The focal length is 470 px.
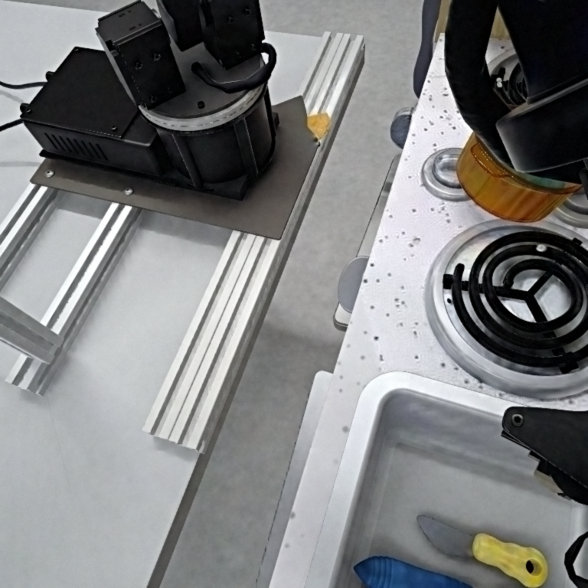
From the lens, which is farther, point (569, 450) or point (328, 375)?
point (328, 375)

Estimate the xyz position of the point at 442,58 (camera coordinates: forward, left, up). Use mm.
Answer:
(450, -143, 227)

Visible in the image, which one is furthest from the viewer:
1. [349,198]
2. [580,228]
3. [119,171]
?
[349,198]

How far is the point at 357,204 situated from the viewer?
1.125 meters

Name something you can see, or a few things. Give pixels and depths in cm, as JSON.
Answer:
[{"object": "amber see-through pot", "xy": [510, 196], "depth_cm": 31.6}, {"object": "knife", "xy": [438, 536], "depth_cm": 32.2}]

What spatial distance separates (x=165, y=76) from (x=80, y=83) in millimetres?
128

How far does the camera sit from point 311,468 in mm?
295

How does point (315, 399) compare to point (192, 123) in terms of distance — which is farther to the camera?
point (315, 399)

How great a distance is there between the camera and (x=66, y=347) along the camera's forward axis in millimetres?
348

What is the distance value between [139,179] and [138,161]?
0.100 ft

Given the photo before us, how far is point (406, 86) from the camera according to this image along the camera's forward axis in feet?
4.225

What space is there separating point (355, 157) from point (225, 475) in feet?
2.662

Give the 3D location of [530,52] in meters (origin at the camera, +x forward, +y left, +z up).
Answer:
(0.073, -0.037, 0.038)

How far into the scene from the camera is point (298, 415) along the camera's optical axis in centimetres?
91.3

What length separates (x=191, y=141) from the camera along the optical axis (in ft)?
1.063

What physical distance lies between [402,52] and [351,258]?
0.708 metres

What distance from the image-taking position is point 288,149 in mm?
388

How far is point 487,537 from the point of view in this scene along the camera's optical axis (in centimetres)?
31.3
